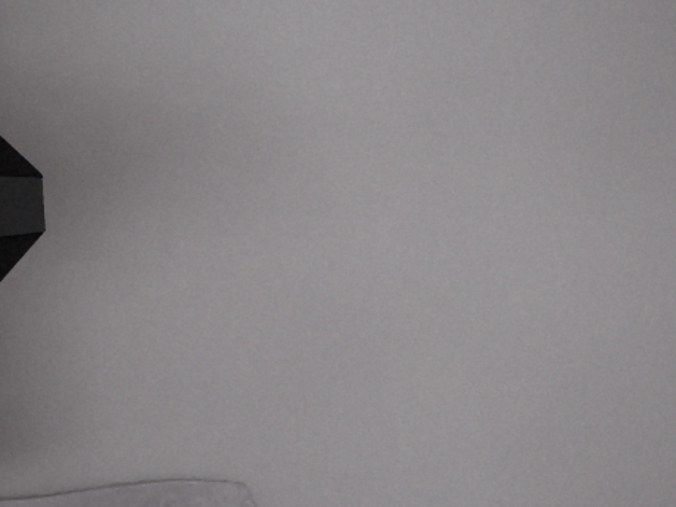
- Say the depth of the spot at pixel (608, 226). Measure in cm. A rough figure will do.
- About 40 centimeters from the camera.
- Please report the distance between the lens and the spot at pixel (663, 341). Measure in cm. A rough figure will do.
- The spot at pixel (663, 341) sits about 43 centimeters away.
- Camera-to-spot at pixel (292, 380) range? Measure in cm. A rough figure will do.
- Roughly 37 centimeters.
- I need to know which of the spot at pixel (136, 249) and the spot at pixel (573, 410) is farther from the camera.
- The farther one is the spot at pixel (573, 410).
